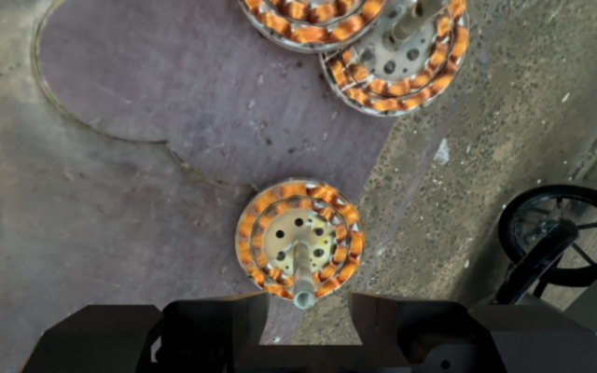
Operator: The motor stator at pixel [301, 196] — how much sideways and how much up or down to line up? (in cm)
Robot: 0 centimetres to the left, then 6 centimetres up
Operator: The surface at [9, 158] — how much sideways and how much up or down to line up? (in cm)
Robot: 22 centimetres to the left, then 9 centimetres up
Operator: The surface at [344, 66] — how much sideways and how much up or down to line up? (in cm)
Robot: 3 centimetres to the right, then 17 centimetres up
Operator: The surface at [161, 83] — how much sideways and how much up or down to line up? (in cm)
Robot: 12 centimetres to the left, then 15 centimetres up
